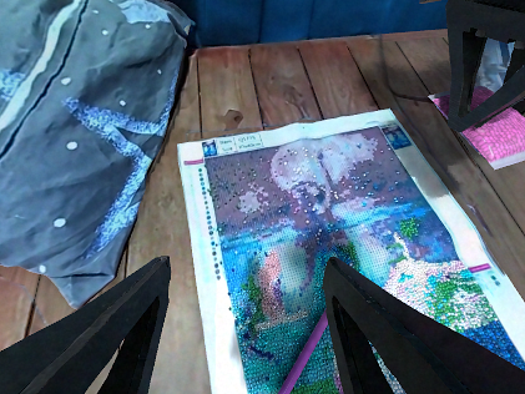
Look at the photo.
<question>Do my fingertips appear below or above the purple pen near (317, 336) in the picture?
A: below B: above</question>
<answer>B</answer>
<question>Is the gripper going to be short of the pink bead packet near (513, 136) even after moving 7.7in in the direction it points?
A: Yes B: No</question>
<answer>B</answer>
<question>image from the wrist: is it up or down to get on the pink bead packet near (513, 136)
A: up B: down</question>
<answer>A</answer>
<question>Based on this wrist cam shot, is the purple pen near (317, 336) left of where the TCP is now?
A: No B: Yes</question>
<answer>A</answer>
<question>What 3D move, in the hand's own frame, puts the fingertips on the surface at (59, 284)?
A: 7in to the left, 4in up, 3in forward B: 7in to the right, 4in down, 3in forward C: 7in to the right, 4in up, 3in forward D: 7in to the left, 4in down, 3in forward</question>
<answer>D</answer>
